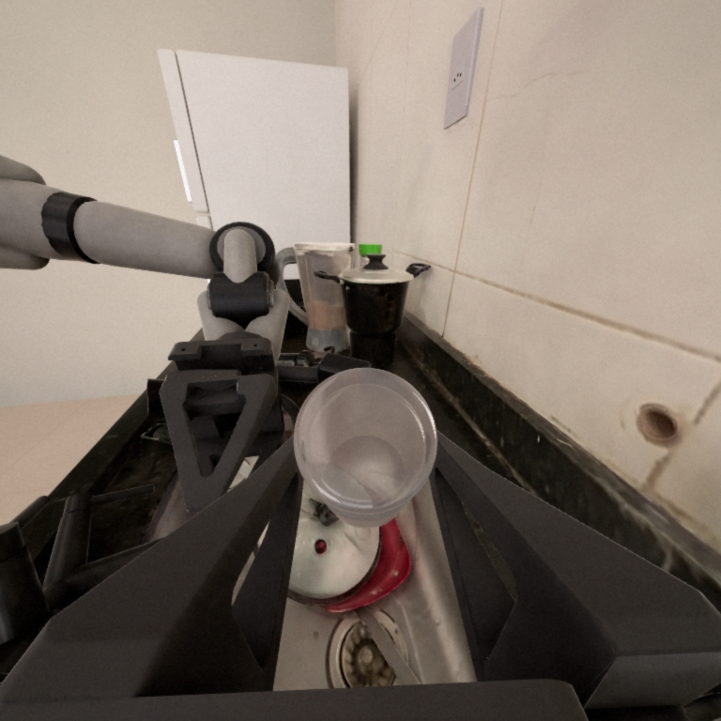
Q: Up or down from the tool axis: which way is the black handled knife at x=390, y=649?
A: down
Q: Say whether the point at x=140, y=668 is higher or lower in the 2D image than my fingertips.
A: lower
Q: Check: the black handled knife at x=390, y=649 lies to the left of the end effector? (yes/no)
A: no
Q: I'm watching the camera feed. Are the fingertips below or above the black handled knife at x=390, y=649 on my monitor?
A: above
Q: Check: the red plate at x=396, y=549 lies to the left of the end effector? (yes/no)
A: no
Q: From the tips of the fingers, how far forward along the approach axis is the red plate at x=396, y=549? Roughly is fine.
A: roughly 15 centimeters
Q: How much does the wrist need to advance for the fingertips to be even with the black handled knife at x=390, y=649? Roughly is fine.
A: roughly 5 centimeters
